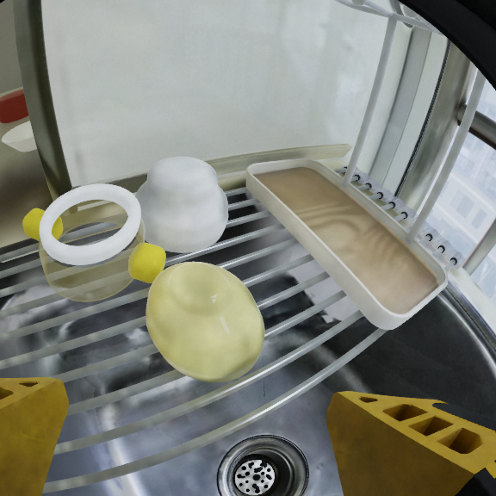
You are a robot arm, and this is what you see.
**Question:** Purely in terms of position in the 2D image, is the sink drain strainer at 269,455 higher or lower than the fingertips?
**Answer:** In the 2D image, the sink drain strainer at 269,455 appears lower than the fingertips.

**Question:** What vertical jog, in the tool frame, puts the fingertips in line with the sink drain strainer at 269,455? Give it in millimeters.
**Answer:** For the arm to point straight at the sink drain strainer at 269,455, its up/down shift in the tool frame is 253 mm down.

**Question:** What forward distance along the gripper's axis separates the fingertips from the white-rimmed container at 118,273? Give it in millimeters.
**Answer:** 87 mm along the approach axis.

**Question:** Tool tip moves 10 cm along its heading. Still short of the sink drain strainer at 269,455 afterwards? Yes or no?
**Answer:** yes

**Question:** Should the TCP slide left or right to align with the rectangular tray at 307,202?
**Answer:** right

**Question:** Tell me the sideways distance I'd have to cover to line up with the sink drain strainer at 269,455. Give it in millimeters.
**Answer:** Probably 81 mm right.

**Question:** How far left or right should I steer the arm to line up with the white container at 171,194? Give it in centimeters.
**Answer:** Should be 1.9 cm left.

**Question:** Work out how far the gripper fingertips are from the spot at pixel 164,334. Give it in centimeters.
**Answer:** The fingertips are 4.7 cm from the spot at pixel 164,334.

